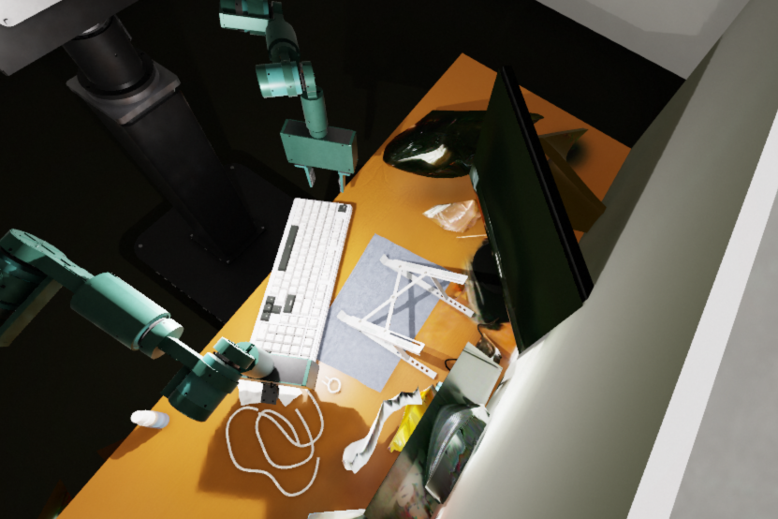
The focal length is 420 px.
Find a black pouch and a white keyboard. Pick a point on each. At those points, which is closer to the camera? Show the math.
Black pouch: pixel (453, 428), depth: about 72.4 cm
White keyboard: pixel (304, 264), depth: about 97.7 cm
Comparison: 72.4 < 97.7
Answer: black pouch
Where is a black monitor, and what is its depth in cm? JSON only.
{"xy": [539, 280], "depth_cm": 75.2}
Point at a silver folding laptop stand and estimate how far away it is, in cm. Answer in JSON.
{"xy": [389, 341], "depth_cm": 84.6}
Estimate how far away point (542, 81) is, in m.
2.403
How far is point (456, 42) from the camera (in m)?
2.459
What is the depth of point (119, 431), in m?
1.482
